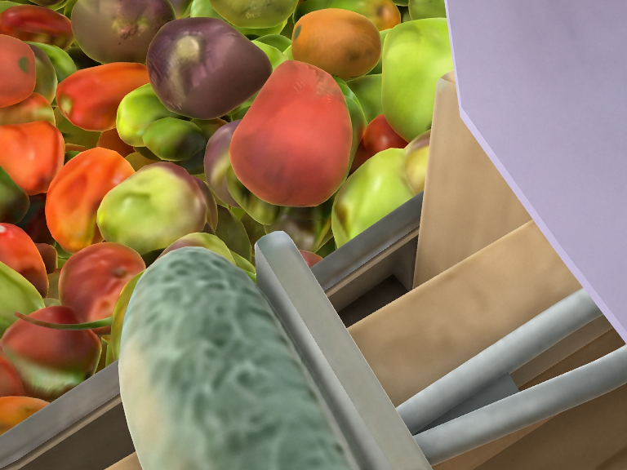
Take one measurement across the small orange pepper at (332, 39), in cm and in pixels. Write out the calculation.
Actual span ≈ 4.2 cm
Opposite edges: (295, 23), (379, 59)
Span in pixels = √((379 - 295)² + (59 - 23)²) = 91 px
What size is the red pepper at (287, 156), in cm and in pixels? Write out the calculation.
Actual span ≈ 5.5 cm
Opposite edges: (261, 199), (336, 82)
Span in pixels = √((336 - 261)² + (199 - 82)²) = 139 px
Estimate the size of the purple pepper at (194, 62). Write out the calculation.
Actual span ≈ 4.7 cm
Opposite edges: (157, 32), (243, 102)
Span in pixels = √((243 - 157)² + (102 - 32)²) = 111 px
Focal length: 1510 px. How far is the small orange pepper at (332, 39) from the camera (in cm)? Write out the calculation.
Distance = focal length · actual span / span in pixels = 1510 · 4.2 / 91 = 69.7 cm
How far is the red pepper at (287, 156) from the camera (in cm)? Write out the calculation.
Distance = focal length · actual span / span in pixels = 1510 · 5.5 / 139 = 59.7 cm
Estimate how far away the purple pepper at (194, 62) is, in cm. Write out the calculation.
Distance = focal length · actual span / span in pixels = 1510 · 4.7 / 111 = 63.9 cm
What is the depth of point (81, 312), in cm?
57.3
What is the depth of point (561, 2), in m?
0.194
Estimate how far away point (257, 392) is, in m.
0.346
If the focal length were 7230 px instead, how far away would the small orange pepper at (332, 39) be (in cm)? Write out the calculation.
Distance = focal length · actual span / span in pixels = 7230 · 4.2 / 91 = 333.7 cm
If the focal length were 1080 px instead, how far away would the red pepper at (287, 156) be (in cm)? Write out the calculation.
Distance = focal length · actual span / span in pixels = 1080 · 5.5 / 139 = 42.7 cm
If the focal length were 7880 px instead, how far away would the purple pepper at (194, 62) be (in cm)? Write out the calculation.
Distance = focal length · actual span / span in pixels = 7880 · 4.7 / 111 = 333.7 cm
